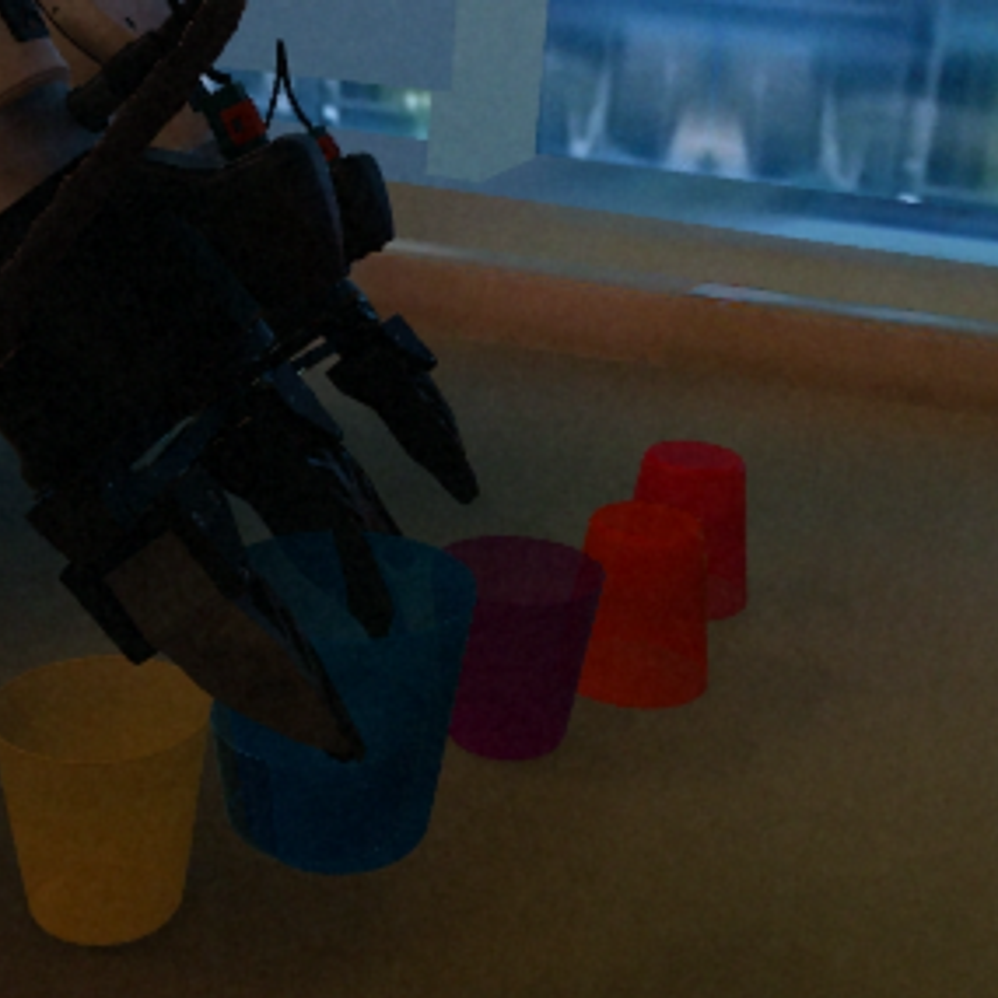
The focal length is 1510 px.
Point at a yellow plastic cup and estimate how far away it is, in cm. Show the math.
Pixel: (103, 852)
Edge pixels: (88, 659), (149, 934)
Span in pixels = sqrt((149 - 88)**2 + (934 - 659)**2) = 282 px
Physical span ~ 10.3 cm
Distance = focal length * physical span / span in pixels = 1510 * 10.3 / 282 = 55.2 cm
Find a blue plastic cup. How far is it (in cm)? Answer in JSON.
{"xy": [411, 677], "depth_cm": 41.4}
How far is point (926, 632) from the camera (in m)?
0.829
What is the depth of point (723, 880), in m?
0.597
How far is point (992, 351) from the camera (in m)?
1.245
